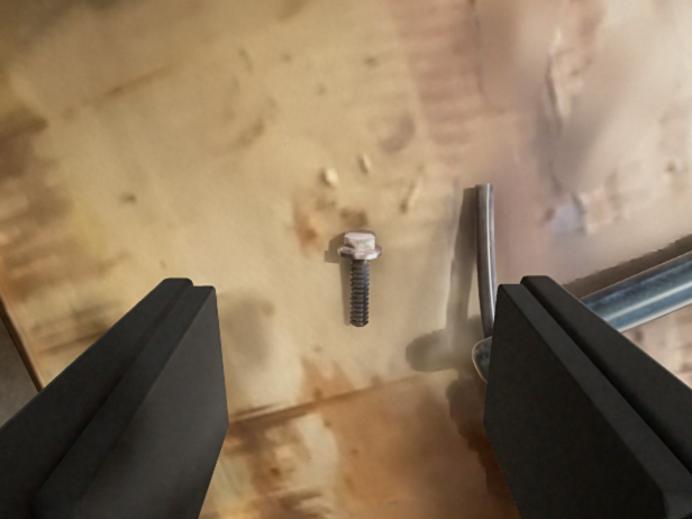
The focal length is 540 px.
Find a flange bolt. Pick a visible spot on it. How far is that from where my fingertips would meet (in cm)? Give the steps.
Where the fingertips would meet: pixel (355, 357), depth ≈ 7.6 cm
Flange bolt: pixel (352, 247), depth ≈ 15.0 cm
Forward = object depth − fingertip depth = 15.0 − 7.6 = 7.4 cm
Right of the fingertips ≈ 0.2 cm
Down from the fingertips ≈ -2.3 cm
Straight-line distance = √(forward² + right² + down²) = √(7.4² + 0.2² + (-2.3)²) = 7.8 cm
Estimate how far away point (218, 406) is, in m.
0.07
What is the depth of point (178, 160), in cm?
16.0
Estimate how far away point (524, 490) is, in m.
0.06
